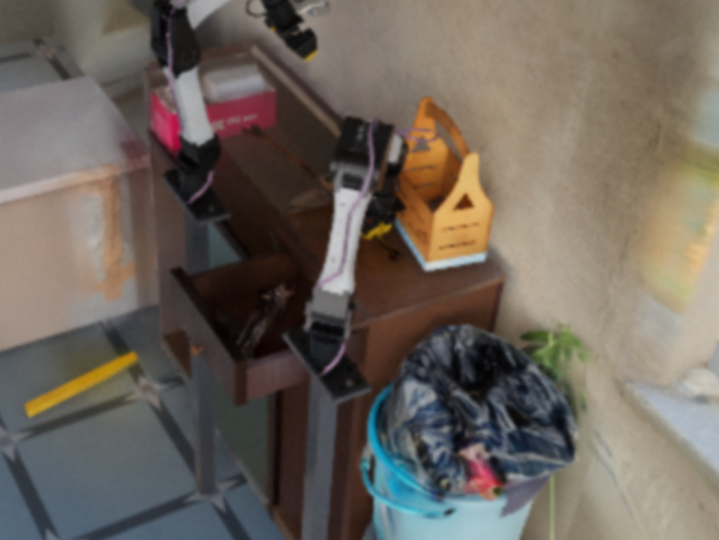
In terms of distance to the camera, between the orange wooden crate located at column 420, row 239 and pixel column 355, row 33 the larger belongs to pixel column 355, row 33.
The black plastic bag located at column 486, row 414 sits 6.9 feet from the camera.
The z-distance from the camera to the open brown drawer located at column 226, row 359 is 7.1 feet.
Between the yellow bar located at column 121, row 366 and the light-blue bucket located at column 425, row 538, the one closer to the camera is the light-blue bucket.
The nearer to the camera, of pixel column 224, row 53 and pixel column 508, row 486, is pixel column 508, row 486.
